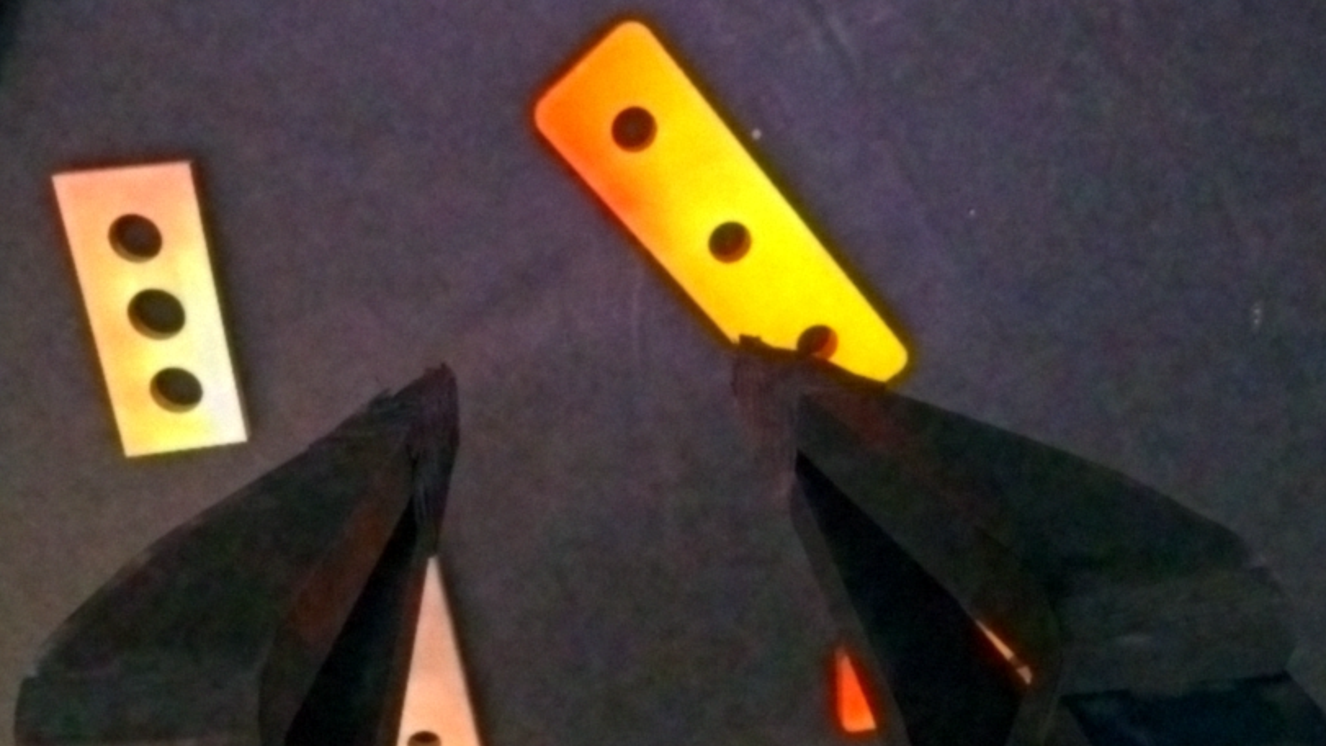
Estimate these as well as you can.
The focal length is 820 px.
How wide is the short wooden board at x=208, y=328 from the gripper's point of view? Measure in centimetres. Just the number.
3
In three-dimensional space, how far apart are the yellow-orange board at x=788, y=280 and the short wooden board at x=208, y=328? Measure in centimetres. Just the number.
14
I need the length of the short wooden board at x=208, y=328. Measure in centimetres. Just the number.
7
